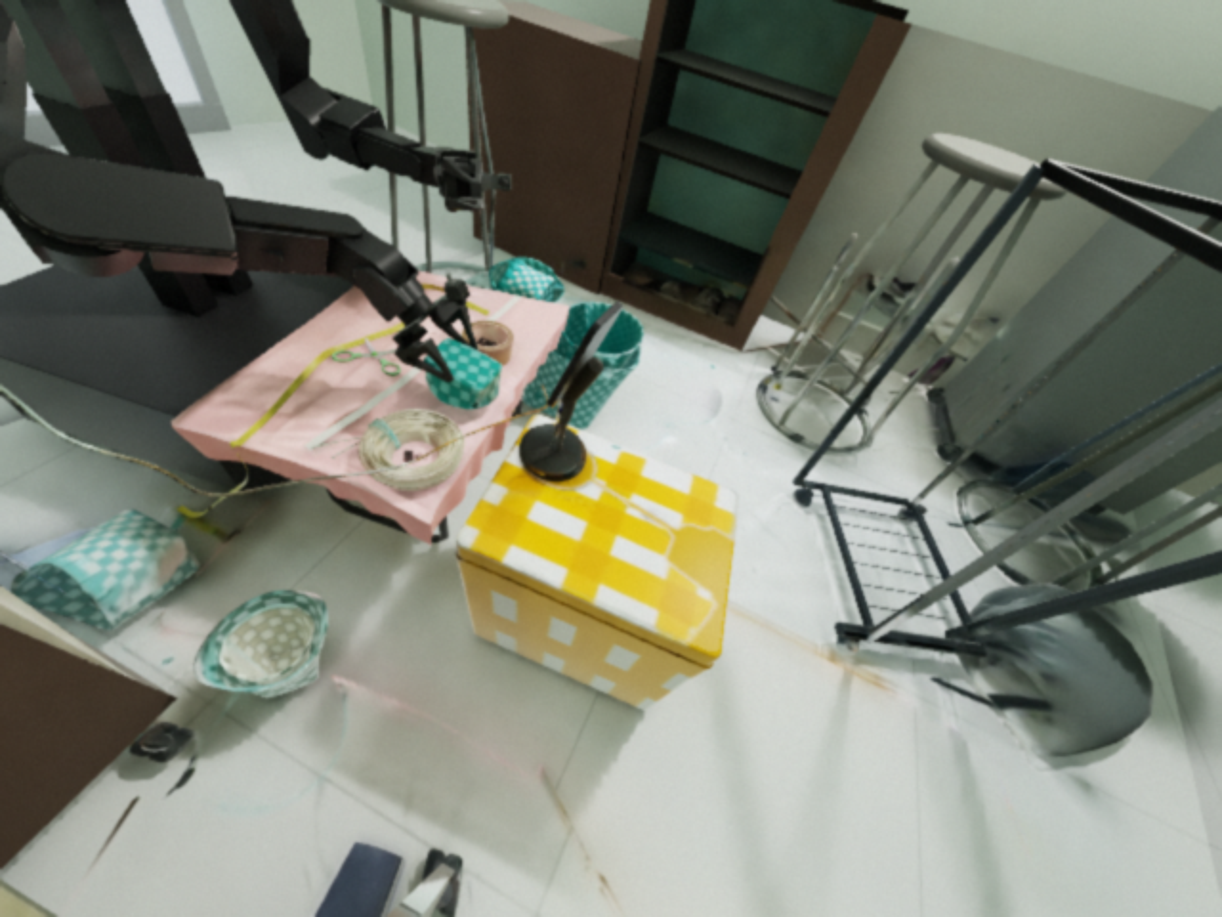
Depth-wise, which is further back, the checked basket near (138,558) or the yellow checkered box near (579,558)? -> the checked basket
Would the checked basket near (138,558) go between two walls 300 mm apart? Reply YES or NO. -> YES
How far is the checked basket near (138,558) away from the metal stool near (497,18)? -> 1259 mm
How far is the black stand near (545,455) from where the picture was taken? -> 699 mm
